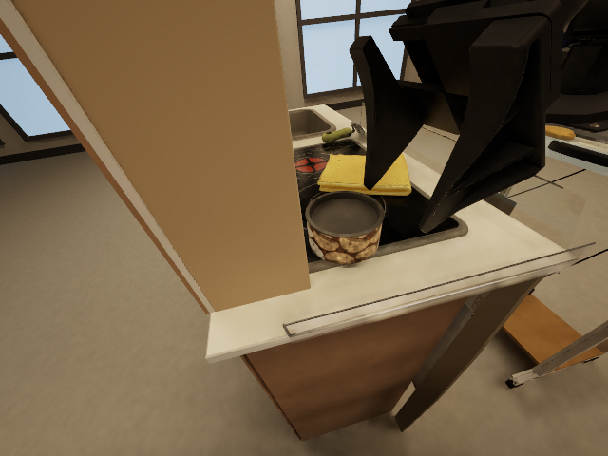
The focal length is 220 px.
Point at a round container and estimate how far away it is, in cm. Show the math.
Position in the image: (351, 227)
Opposite edges: (307, 227), (381, 227)
Apparent size = 381 − 307 = 74 px
Physical size ≈ 5.7 cm
Distance = focal length × physical size ÷ apparent size = 220 × 5.7 ÷ 74 = 16.9 cm
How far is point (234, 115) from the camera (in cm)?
8.9
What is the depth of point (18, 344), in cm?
89.9
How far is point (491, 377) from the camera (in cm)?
66.7
